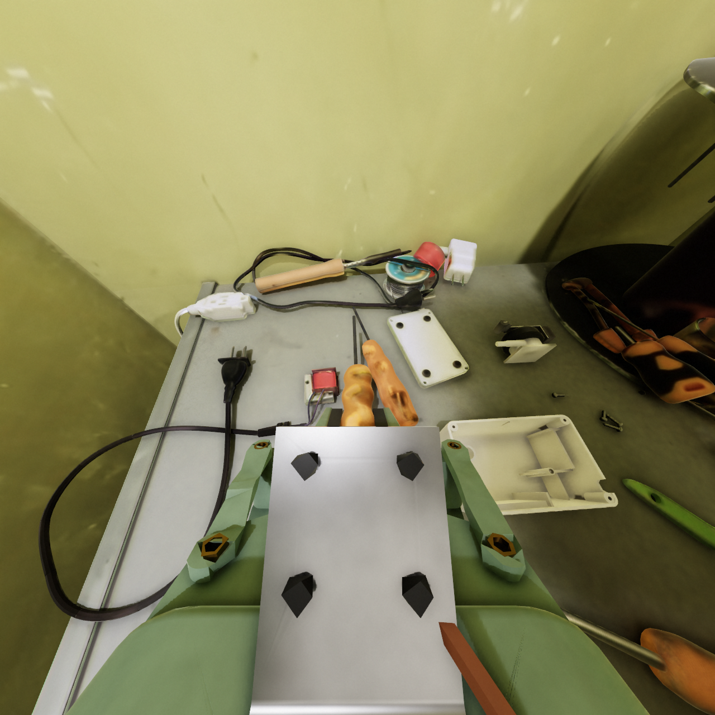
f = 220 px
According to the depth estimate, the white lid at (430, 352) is 9 in from the camera.
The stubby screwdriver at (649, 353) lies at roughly 8 in from the camera.
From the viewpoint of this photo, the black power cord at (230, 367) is 8 in away.
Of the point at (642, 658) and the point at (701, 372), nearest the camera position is the point at (642, 658).
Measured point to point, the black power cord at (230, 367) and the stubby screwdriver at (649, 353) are 16 in apart.
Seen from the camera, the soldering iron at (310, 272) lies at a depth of 11 in.
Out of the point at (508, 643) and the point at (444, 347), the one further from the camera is the point at (444, 347).
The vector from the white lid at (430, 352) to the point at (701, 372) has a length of 9 in.
